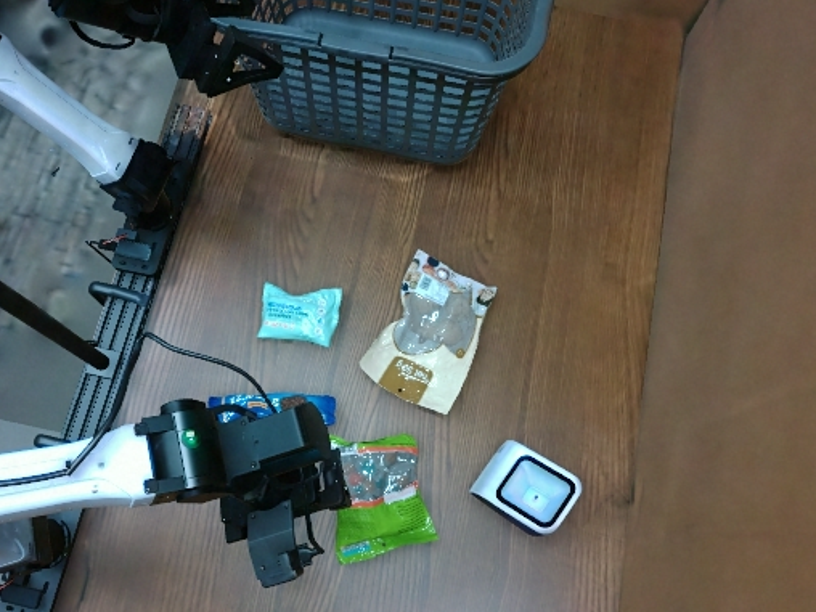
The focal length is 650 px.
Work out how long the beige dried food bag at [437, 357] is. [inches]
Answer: approximately 8.3 inches
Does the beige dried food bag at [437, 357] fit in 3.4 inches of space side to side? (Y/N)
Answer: N
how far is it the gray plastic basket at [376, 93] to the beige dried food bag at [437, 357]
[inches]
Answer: approximately 14.5 inches
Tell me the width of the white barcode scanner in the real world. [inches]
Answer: approximately 4.8 inches
